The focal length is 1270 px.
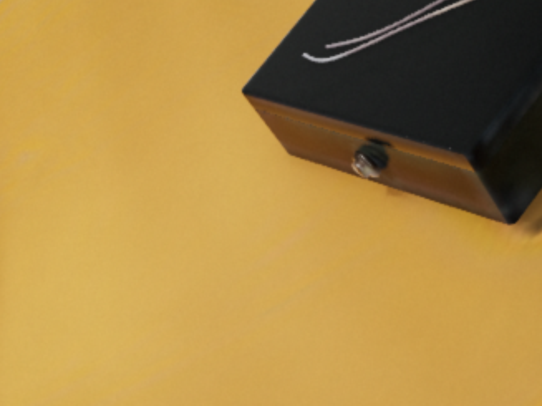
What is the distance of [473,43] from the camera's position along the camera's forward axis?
2.964ft

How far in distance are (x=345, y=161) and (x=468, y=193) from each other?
0.432ft

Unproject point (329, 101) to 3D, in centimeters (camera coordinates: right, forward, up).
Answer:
(4.3, 94.6, 7.4)

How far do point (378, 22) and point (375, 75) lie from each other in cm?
6.0

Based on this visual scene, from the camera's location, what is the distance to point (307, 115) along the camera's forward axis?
0.961 metres

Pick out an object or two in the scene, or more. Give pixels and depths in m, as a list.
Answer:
- black box (516,78): 0.857 m

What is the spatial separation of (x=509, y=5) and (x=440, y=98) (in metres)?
0.088

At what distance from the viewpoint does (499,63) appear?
2.873 feet

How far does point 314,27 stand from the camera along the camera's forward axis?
1.018 metres

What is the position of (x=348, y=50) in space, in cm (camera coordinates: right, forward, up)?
(5.9, 97.4, 11.5)

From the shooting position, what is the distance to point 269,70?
1.012 meters

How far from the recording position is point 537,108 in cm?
86.8

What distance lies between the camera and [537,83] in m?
0.862

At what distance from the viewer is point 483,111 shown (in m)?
0.853

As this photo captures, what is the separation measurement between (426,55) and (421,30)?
0.030 m
